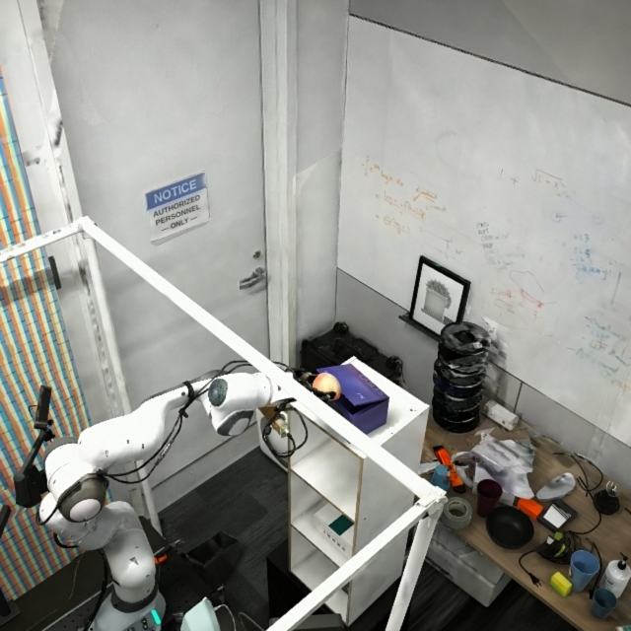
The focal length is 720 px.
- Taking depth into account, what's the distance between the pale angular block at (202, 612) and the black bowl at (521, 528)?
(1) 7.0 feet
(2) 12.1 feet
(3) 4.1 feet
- (3) 4.1 feet
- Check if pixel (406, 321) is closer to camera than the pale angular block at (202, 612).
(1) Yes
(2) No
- (2) No
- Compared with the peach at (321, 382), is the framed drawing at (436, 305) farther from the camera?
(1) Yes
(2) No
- (1) Yes
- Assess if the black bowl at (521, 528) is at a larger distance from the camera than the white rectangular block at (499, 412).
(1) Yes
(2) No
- (2) No
